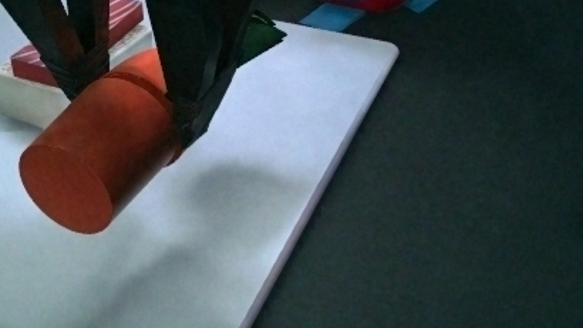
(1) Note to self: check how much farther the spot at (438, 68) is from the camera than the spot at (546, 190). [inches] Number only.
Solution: 3.3
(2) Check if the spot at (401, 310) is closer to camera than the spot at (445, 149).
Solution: Yes.
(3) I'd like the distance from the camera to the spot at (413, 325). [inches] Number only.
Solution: 14.9
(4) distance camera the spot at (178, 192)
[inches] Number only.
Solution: 16.8
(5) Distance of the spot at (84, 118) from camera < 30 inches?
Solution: Yes.
